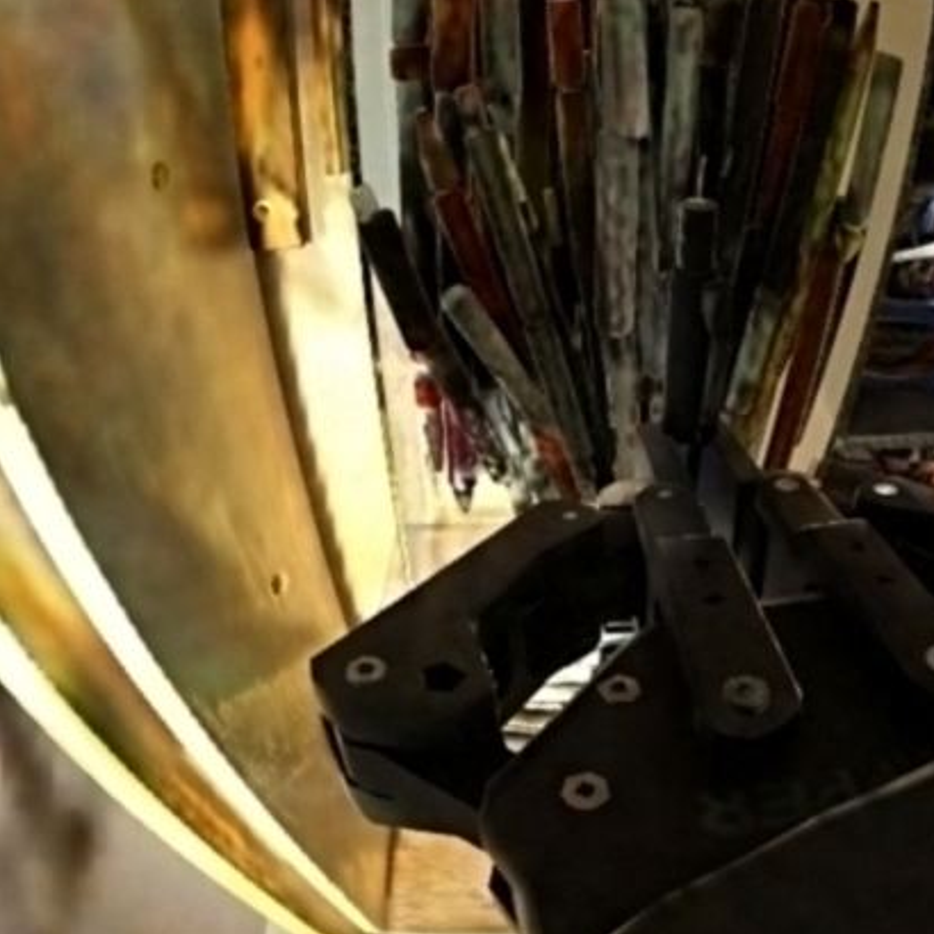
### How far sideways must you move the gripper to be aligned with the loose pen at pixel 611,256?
Left 1.4 cm.

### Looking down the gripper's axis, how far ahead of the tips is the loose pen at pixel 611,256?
~3.5 cm.

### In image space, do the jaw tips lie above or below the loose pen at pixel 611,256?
Below.

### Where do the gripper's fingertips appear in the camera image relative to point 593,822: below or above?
Above.

